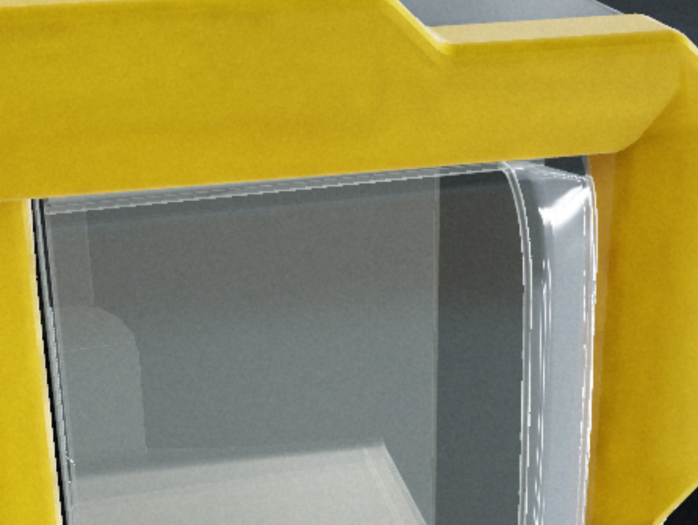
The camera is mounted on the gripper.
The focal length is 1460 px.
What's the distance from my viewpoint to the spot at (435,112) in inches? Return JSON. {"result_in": 7.7}
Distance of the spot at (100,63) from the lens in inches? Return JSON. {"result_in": 7.2}
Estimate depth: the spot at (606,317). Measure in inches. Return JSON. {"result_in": 8.5}
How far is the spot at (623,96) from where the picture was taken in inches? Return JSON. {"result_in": 7.9}
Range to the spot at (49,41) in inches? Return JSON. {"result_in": 7.1}
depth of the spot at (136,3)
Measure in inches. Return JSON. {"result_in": 7.2}
